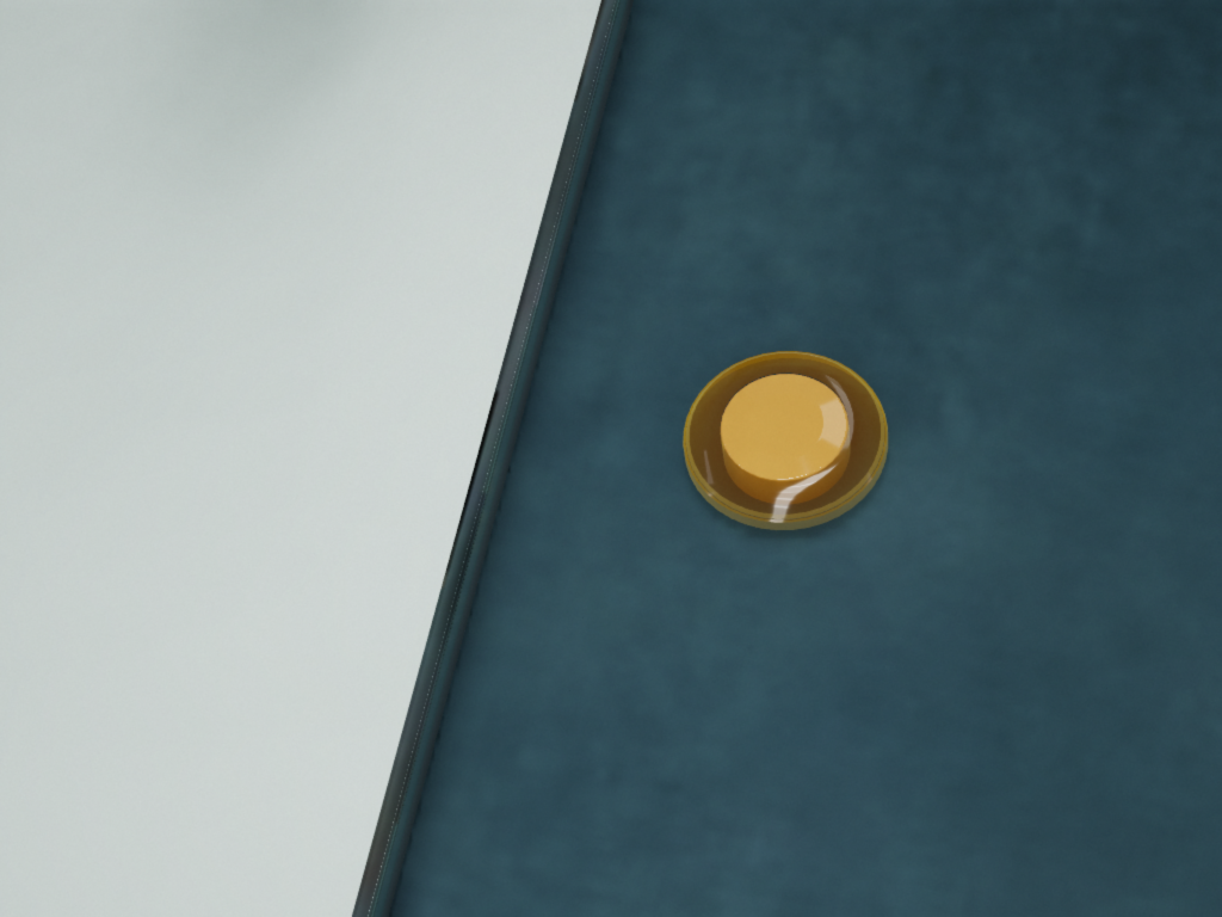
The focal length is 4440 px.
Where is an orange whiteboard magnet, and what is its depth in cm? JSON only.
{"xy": [791, 475], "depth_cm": 64.8}
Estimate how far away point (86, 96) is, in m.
0.694
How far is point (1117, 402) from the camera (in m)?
0.658
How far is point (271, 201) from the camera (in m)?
0.680
